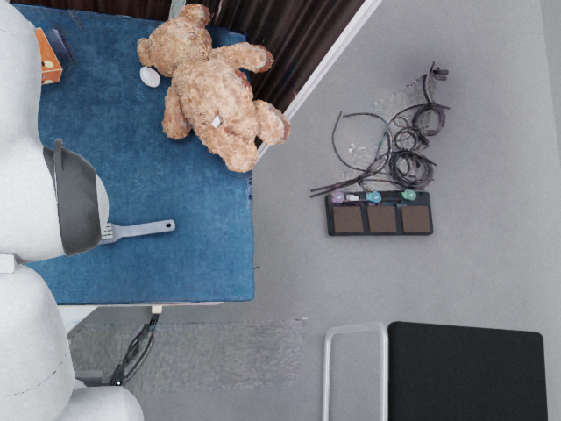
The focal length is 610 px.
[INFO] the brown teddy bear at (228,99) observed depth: 1.2 m.
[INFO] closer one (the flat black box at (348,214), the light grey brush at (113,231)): The light grey brush.
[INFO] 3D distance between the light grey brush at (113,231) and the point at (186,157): 0.2 m.
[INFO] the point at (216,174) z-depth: 1.3 m.
